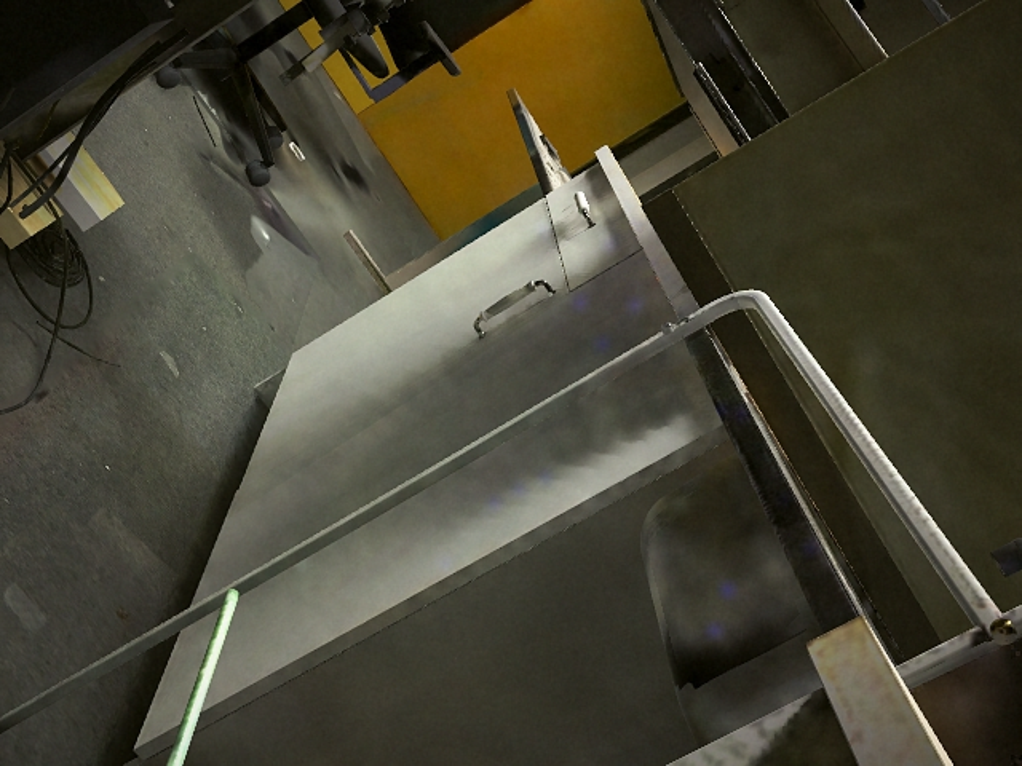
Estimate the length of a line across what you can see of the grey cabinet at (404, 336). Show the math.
Real size: about 62.0 cm
Edge pixels: (266, 419), (557, 245)
Size in pixels = sqrt((557 - 266)^2 + (419 - 245)^2) = 339 px
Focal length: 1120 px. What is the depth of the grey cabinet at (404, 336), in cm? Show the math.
Distance from the camera = focal length * real size / size in pixels = 1120 * 62.0 / 339 = 204.8 cm
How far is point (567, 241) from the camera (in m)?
1.908
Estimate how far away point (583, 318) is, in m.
1.575
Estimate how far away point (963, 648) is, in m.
0.550
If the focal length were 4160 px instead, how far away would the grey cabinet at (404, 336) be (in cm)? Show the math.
Distance from the camera = focal length * real size / size in pixels = 4160 * 62.0 / 339 = 760.8 cm
